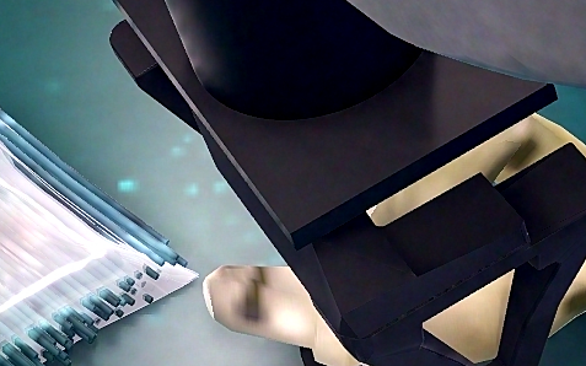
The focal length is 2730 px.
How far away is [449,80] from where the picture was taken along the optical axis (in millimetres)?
586

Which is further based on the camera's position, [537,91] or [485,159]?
[485,159]

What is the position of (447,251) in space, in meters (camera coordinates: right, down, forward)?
(0.033, 0.015, 0.585)

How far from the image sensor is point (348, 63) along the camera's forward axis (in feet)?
1.902

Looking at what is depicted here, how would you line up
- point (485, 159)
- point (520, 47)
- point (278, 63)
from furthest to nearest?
point (485, 159)
point (278, 63)
point (520, 47)

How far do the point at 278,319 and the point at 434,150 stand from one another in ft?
0.370

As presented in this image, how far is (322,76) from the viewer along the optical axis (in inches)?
22.85

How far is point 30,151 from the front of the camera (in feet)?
2.463

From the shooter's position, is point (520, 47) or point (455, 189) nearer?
point (520, 47)

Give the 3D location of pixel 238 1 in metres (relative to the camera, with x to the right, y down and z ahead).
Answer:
(-0.011, -0.037, 0.564)

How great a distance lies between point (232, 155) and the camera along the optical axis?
23.16 inches

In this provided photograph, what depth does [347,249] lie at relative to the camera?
58.3 centimetres

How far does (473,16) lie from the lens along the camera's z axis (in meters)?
0.436

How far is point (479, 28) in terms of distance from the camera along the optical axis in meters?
0.438

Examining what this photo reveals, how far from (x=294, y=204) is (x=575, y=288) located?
113 millimetres

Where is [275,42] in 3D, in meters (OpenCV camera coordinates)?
(-0.004, -0.029, 0.572)

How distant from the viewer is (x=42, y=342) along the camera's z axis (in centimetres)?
69.6

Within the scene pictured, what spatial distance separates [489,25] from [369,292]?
151 mm

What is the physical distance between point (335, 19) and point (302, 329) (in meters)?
0.126

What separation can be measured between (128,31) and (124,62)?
1.0 cm

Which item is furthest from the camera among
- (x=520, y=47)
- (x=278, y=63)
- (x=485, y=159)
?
(x=485, y=159)

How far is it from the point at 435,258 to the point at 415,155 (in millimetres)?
24

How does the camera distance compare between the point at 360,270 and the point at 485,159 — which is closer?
the point at 360,270
